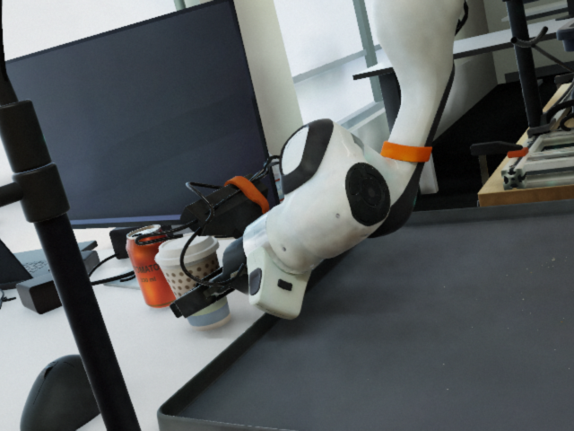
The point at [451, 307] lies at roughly 84.1 cm from the camera.
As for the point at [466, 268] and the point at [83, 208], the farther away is the point at [83, 208].
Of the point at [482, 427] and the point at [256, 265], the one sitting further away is the point at [256, 265].
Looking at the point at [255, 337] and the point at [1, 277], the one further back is the point at [1, 277].
